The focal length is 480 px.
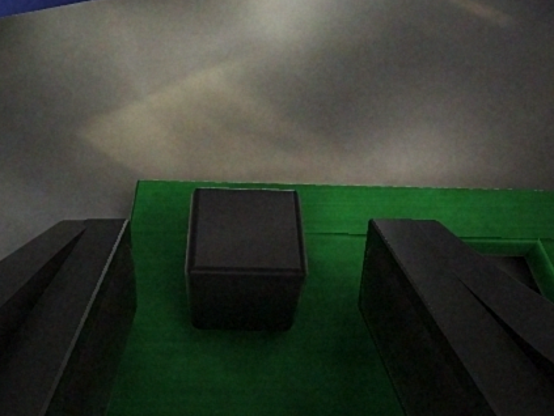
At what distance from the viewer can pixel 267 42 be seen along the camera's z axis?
18.6 centimetres

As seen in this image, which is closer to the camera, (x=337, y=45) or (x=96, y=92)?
(x=96, y=92)

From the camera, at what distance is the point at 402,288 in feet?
0.241

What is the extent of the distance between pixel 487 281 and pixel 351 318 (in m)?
0.038

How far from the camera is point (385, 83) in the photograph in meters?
0.175

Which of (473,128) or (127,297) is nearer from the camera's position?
(127,297)

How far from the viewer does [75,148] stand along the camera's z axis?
13.9cm

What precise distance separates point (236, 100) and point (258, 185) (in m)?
0.047

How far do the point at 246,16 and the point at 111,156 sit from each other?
95 millimetres

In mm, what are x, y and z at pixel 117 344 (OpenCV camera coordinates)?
(-24, 20, 69)

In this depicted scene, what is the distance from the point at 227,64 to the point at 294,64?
25 mm

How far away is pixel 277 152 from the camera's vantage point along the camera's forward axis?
14.7 centimetres

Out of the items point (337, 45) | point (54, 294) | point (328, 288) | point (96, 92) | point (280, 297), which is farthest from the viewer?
point (337, 45)

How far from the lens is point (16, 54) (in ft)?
0.549

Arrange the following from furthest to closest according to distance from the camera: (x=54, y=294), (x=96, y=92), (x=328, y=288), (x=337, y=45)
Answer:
(x=337, y=45) > (x=96, y=92) > (x=328, y=288) > (x=54, y=294)

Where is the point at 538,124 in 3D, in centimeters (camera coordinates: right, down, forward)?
(8.5, -2.7, 16.7)

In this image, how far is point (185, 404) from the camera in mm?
89

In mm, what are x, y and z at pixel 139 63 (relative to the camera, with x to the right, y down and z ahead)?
(-51, -53, 170)

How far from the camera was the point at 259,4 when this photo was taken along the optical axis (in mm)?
205

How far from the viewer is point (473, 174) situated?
0.487 feet

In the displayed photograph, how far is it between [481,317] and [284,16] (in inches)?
6.57

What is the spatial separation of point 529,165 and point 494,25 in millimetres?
84

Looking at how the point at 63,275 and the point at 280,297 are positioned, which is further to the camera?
the point at 280,297
